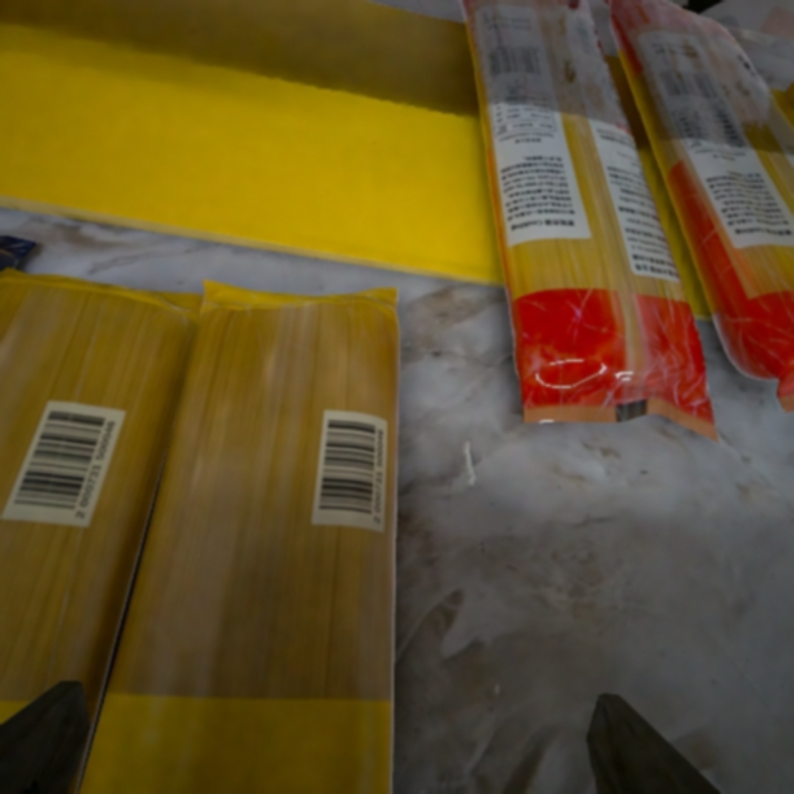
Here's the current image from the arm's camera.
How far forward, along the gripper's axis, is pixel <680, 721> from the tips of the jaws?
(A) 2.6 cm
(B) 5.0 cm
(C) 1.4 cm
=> (B)
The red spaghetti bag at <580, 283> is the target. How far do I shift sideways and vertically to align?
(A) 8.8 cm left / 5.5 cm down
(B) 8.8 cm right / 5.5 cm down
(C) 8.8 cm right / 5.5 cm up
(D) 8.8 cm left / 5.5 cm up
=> (C)
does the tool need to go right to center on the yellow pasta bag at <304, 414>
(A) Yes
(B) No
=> (B)
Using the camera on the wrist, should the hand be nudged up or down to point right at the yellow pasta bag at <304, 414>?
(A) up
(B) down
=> (A)
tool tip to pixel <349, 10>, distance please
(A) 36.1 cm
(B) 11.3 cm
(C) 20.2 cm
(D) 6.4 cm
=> (A)
